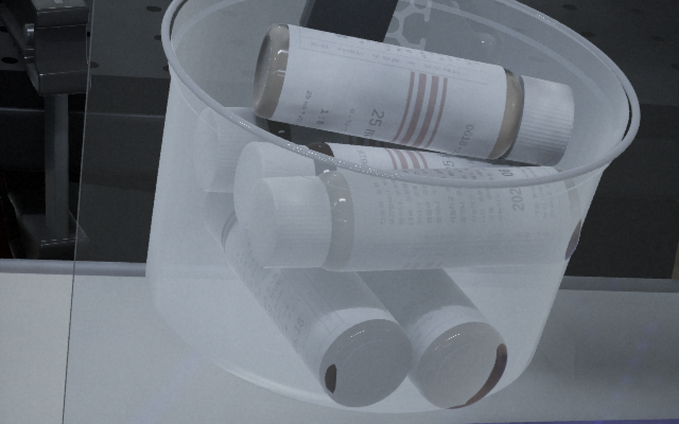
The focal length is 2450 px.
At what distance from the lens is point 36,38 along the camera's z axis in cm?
87.0

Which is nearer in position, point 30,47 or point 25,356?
point 25,356

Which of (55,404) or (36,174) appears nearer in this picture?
(55,404)

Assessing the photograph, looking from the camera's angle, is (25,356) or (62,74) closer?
(25,356)

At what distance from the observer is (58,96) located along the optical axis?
0.882 m

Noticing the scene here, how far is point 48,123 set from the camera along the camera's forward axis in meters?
0.897

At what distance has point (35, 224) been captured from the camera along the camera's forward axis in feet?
3.019

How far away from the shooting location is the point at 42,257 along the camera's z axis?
902 millimetres

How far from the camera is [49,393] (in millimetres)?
758

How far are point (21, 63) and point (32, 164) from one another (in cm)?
3.9

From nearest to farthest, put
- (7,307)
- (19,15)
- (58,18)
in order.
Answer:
(7,307)
(58,18)
(19,15)

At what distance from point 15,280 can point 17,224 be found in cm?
14.8

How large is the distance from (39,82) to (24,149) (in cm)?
4.7

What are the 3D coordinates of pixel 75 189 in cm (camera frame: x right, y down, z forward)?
(-15.8, -1.4, 147.0)

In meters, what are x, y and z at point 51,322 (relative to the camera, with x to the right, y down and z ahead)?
(-0.094, 0.036, 0.799)

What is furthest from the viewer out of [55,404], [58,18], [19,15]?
[19,15]

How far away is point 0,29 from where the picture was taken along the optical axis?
3.056ft

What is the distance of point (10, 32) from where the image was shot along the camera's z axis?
919mm

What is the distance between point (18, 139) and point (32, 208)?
40 millimetres

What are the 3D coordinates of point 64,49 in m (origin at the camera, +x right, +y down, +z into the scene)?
(-0.098, -0.058, 0.874)

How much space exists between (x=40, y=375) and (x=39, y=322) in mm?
34

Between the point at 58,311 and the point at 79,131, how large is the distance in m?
0.121

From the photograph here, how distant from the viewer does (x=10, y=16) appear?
93.5 cm
